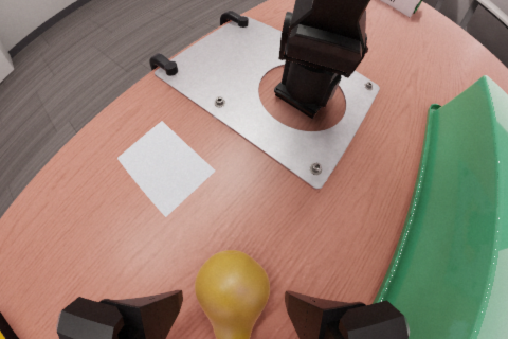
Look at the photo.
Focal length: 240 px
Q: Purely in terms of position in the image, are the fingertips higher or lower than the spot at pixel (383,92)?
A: In the image, the fingertips appear lower than the spot at pixel (383,92).
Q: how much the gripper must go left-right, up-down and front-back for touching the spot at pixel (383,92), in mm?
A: The arm brings its fingertips to the spot at pixel (383,92) by translating the gripper 239 mm to the right, 221 mm up and 150 mm forward.
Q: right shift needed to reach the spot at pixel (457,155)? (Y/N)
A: Y
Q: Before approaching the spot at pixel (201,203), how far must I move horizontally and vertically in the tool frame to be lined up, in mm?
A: Aligning the claw with the spot at pixel (201,203) in the gripper's frame takes 35 mm to the left and 66 mm up.
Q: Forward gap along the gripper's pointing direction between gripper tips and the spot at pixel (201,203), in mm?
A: Only counting the approach direction, the spot at pixel (201,203) is forward of the fingertip plane by 75 mm.
